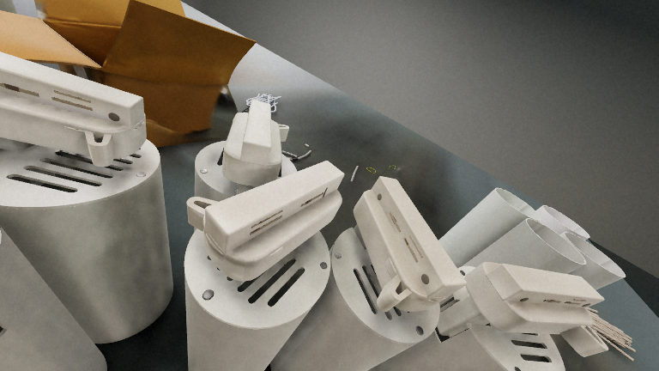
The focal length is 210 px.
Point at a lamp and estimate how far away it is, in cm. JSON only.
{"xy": [233, 302], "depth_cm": 10.2}
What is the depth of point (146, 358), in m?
0.209
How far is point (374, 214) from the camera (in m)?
0.136
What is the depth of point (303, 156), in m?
0.603
